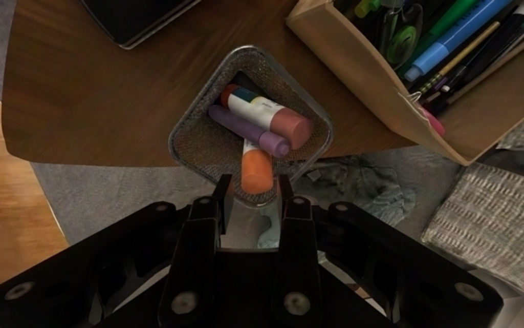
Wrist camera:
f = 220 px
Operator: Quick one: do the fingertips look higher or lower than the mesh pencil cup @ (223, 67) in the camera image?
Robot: lower
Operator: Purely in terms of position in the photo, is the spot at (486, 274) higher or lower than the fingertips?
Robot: lower
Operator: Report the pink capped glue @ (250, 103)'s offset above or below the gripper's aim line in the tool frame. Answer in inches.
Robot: 2 up
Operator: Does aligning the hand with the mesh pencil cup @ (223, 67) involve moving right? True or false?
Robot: false
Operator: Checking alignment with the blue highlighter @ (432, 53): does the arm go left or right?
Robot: right
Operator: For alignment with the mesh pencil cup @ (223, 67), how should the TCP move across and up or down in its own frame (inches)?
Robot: 1 left, 3 up
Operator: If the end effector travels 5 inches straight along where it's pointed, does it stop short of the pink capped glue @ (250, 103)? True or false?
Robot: false
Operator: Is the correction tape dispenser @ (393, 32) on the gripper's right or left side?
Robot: right
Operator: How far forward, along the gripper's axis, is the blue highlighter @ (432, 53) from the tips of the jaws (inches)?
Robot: 3
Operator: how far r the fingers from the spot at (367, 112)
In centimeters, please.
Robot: 21
